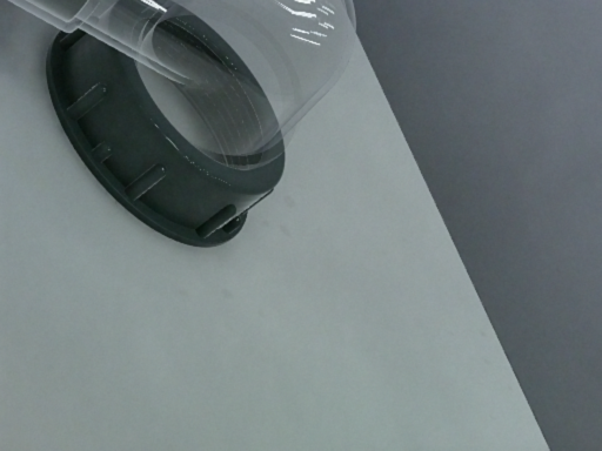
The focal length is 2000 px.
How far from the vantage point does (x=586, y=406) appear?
2.133 feet

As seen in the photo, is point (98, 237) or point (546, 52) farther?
point (546, 52)

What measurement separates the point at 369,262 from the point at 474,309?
0.050 m

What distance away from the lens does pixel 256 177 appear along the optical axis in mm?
503

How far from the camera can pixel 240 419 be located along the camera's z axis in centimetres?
47.5

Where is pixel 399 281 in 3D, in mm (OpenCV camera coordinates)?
(28, 16, 578)

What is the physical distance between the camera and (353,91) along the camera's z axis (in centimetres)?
62.8

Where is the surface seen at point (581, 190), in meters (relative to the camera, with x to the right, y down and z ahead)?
(0.093, -0.011, 0.662)

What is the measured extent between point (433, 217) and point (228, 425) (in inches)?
6.62

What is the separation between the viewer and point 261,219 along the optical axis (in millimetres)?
538

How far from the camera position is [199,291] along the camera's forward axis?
493mm

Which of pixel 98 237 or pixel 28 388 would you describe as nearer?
pixel 28 388

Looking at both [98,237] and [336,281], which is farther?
[336,281]

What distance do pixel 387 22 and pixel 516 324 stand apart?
0.124 m

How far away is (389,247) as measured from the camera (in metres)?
0.586

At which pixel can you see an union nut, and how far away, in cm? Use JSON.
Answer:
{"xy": [125, 153], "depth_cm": 48.6}

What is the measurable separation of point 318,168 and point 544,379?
0.426ft

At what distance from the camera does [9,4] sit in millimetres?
502
